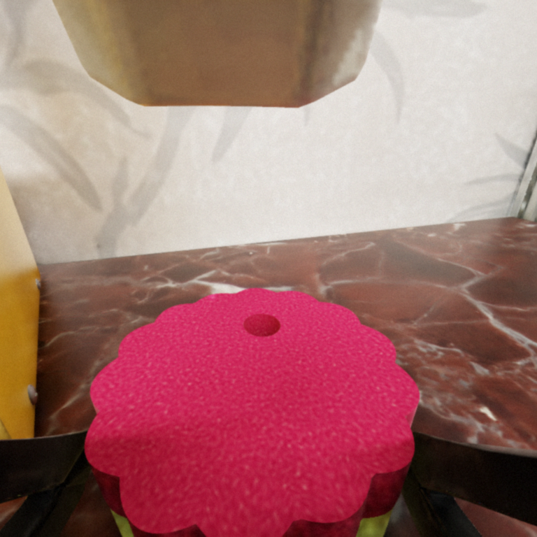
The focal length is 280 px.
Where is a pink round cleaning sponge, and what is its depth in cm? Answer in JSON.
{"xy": [256, 371], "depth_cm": 9.5}
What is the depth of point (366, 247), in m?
0.30
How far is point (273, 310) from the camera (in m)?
0.13
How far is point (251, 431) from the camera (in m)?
0.08
